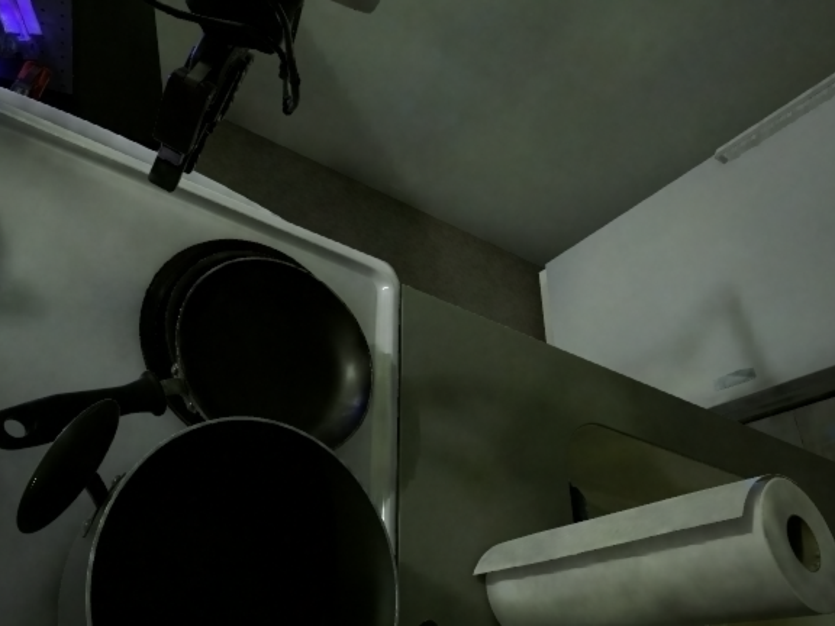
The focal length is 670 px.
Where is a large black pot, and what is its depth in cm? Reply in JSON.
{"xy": [303, 557], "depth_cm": 58.3}
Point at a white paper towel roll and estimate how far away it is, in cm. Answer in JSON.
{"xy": [706, 557], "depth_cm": 49.1}
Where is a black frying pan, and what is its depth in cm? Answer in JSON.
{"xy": [250, 320], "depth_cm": 66.4}
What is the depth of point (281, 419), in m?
0.633
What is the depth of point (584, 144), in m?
2.071
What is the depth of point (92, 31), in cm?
97.3
